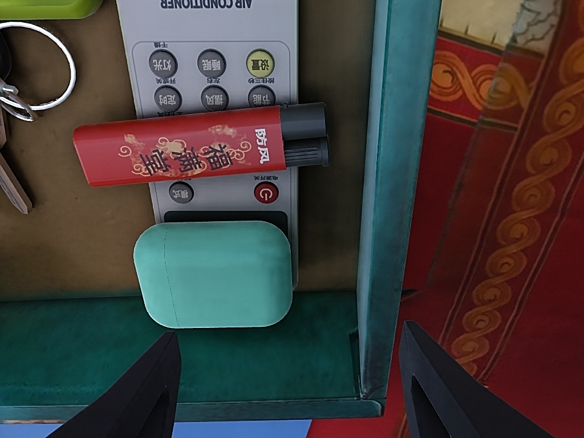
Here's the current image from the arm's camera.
[request] Depth-wise, the red lighter @ 155,143 or the spot at 493,316: which comes first?
[reply] red lighter @ 155,143
[request] Depth-wise, the spot at 228,402 or the spot at 55,8: which comes first?
[reply] spot at 55,8
[request] Depth-wise, the spot at 64,353 or the mint green earbud case @ 244,265: which comes first?
[reply] mint green earbud case @ 244,265
[request] Depth-wise, the spot at 47,384 or the spot at 84,425: which comes first?
[reply] spot at 84,425
